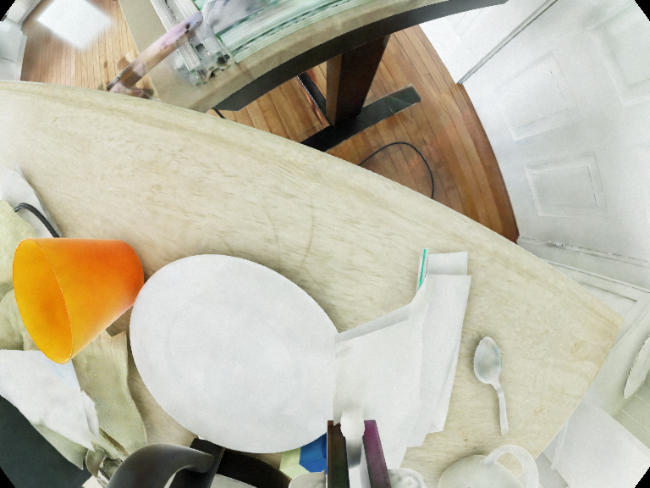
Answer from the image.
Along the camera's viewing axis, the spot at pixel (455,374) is 18.3 centimetres out.
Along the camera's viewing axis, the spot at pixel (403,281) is 17.3 centimetres out.
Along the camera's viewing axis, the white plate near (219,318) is 17.5 centimetres out.
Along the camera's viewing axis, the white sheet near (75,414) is 13.6 centimetres out.
